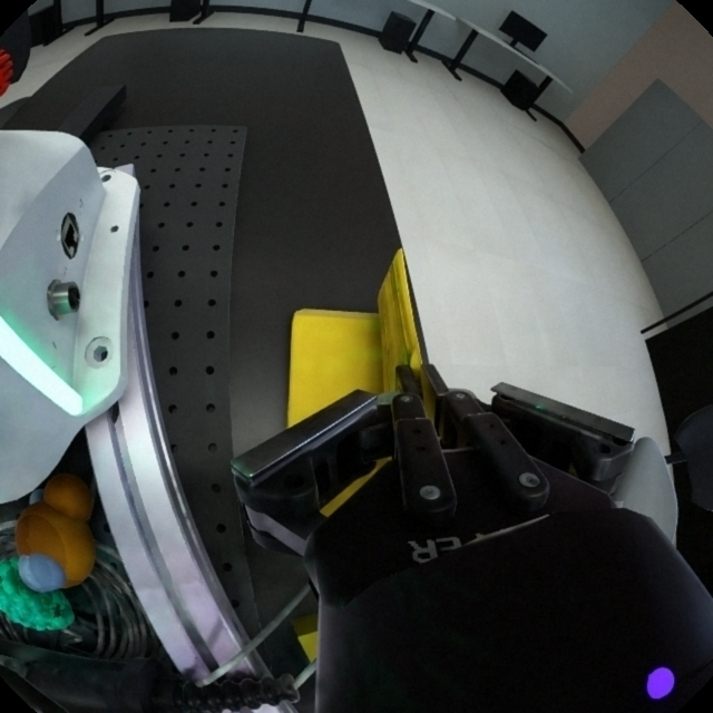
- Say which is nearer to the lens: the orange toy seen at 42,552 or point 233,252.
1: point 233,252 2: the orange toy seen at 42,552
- 2: the orange toy seen at 42,552
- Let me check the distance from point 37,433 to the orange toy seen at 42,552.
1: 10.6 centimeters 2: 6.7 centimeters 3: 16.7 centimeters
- 2: 6.7 centimeters
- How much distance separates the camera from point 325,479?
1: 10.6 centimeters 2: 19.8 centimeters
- 1: 10.6 centimeters
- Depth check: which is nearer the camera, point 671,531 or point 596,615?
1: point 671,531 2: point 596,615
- 2: point 596,615
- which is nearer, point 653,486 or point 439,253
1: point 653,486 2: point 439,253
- 1: point 653,486
